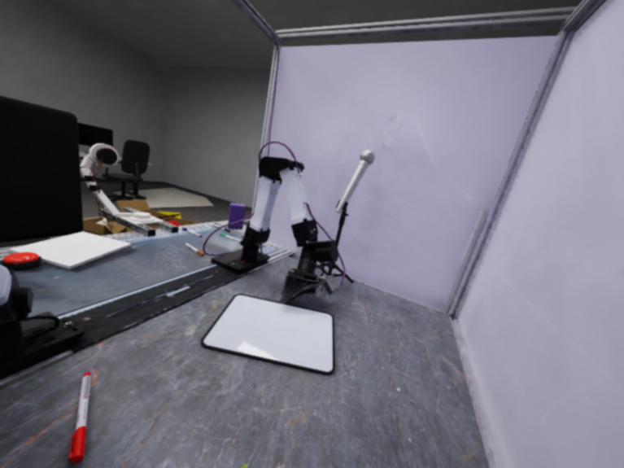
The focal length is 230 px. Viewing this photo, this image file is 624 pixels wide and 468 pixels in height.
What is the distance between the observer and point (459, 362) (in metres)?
0.607

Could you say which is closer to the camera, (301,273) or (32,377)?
(32,377)

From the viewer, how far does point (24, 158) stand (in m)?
1.105

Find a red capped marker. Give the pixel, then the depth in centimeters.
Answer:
[78,455], 28.5 centimeters

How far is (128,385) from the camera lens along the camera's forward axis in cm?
38.7

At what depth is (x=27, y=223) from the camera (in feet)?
3.843

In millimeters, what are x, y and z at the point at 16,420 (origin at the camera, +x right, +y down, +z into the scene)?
(-404, 255, 314)

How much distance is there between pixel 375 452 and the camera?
14.29 inches

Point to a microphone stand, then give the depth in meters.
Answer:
(369, 157), 0.816 meters

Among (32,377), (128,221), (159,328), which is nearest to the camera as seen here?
(32,377)

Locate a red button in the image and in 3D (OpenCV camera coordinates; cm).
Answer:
(14, 259), at (-78.4, 6.7, 60.3)

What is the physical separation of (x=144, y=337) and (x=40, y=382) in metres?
0.145

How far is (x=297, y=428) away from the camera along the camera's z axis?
374mm

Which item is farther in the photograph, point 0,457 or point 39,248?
point 39,248

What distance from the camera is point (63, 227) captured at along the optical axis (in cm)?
130.0

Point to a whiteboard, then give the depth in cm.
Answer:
[281,334], 56.7 cm

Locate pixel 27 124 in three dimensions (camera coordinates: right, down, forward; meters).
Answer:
(-1.346, -0.518, 1.083)

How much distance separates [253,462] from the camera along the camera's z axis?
0.320 meters

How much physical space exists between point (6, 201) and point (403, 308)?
1856mm

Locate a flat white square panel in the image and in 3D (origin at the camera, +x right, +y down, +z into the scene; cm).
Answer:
(80, 251), at (-75.4, 5.6, 74.5)

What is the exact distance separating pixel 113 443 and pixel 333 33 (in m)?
1.322

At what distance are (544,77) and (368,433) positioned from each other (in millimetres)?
1052
